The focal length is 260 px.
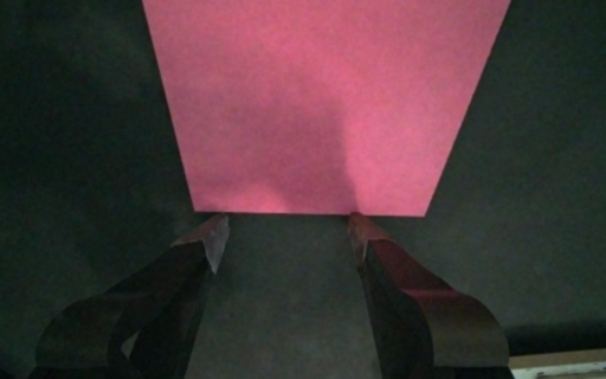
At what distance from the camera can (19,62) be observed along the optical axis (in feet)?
0.31

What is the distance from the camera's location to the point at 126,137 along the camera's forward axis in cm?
11.1

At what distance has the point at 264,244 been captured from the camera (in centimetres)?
14.9

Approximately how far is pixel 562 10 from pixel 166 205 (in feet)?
0.59

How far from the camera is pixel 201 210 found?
0.13 m

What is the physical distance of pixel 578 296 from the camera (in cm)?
18.4

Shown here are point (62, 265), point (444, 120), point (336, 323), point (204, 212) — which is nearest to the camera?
point (444, 120)

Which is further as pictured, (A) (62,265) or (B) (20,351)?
(B) (20,351)

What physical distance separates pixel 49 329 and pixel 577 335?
0.34 m

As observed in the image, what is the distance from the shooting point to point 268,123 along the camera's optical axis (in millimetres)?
106

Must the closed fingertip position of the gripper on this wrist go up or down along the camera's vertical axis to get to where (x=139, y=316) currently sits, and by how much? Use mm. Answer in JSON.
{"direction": "down", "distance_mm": 19}

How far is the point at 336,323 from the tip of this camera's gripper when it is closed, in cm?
11.2

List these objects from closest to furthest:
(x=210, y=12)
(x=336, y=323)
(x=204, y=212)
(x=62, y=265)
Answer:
(x=210, y=12), (x=204, y=212), (x=62, y=265), (x=336, y=323)

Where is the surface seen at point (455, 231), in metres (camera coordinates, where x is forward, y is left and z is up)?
(0.146, -0.087, -0.024)

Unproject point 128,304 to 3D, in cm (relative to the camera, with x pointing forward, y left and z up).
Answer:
(7.1, 4.8, -3.2)

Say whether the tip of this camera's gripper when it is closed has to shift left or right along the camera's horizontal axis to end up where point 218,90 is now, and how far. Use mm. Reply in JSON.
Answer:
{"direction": "left", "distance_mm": 25}

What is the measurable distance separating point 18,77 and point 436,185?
0.589ft

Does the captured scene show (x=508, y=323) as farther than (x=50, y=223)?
Yes

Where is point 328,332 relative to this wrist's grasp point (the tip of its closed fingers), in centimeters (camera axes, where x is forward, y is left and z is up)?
(6.8, -2.8, -9.7)

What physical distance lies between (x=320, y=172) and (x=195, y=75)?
0.06 metres

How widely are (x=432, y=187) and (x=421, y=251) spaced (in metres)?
0.05

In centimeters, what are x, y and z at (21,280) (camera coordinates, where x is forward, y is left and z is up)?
(16.4, 18.0, -5.8)

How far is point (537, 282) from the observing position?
0.17 meters

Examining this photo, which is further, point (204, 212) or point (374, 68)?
point (204, 212)

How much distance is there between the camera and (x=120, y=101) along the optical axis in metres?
0.10

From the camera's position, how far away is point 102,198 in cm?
12.9

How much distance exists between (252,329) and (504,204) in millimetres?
191
